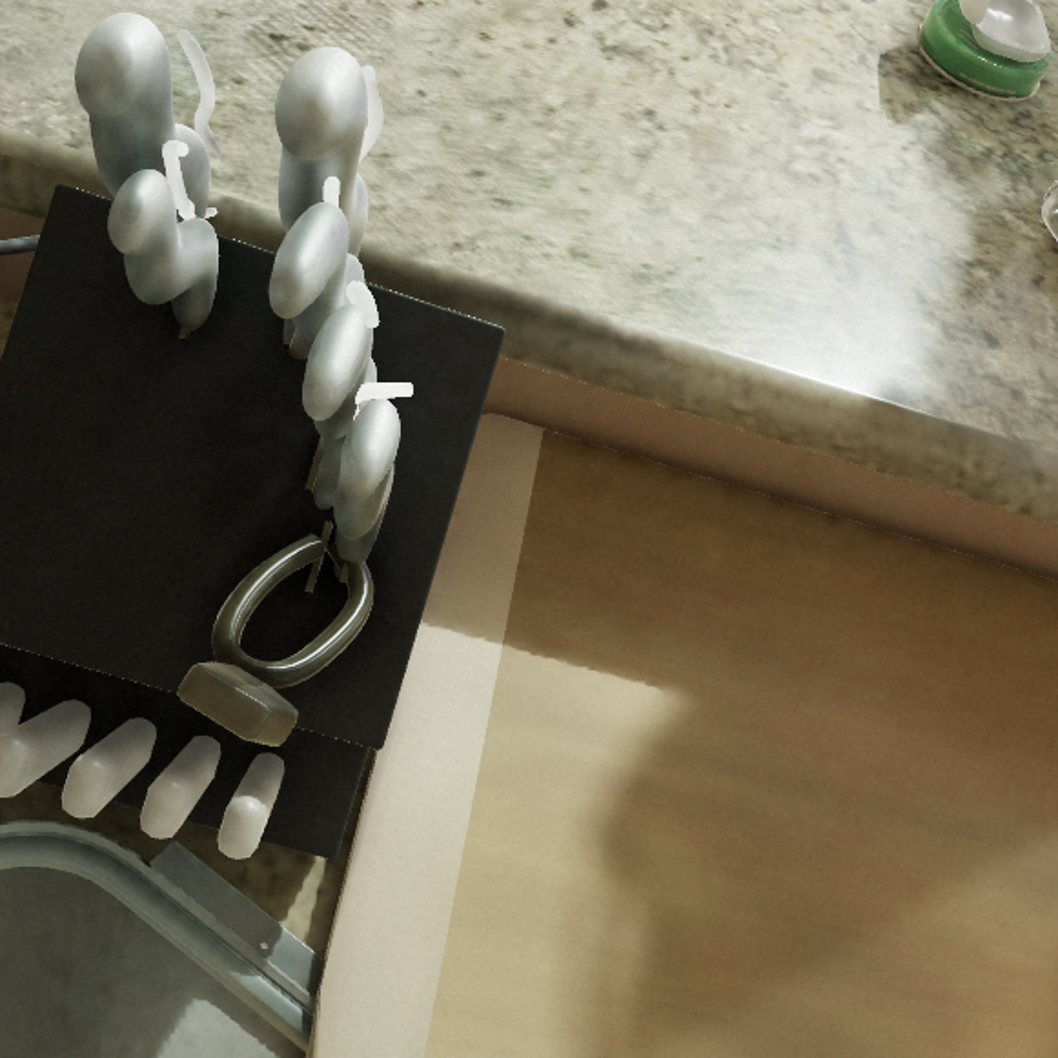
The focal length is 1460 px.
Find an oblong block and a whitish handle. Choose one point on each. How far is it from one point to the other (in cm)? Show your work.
Oblong block: at (268, 722), depth: about 31.6 cm
Whitish handle: at (186, 773), depth: about 41.0 cm
Gap in the image plane: about 5.0 cm
Depth gap = 41.0 - 31.6 = 9.4 cm
Total distance = sqrt(gap in the image plane^2 + depth gap^2) = sqrt(5.0^2 + 9.4^2) = 10.6 cm
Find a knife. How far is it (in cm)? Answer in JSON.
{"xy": [135, 119], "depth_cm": 30.5}
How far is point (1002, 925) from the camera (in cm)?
57.4
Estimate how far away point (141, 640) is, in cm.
39.7
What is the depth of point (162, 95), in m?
0.309
